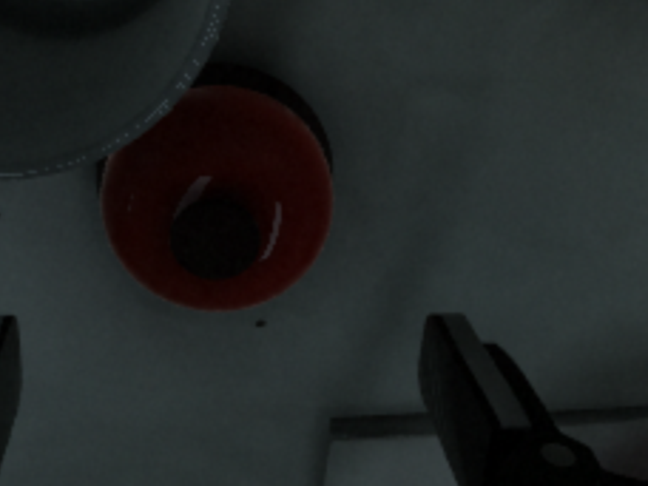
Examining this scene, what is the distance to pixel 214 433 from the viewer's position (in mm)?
289

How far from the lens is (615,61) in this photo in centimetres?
24.2

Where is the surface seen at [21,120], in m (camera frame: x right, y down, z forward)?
(-0.059, -0.023, 0.148)

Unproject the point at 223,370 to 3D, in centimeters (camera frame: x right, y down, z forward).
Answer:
(-3.5, 4.2, 27.6)

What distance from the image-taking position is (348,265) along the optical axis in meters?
0.263

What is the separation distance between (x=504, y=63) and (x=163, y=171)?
0.104 metres

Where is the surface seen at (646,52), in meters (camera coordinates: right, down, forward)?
(0.090, -0.055, 0.242)

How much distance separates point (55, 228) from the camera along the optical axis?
24.1 cm

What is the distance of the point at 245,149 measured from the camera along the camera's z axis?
0.200 m

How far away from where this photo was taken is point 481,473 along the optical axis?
14.7 centimetres

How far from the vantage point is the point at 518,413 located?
146mm

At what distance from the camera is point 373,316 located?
274 mm

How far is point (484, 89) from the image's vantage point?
0.240 m
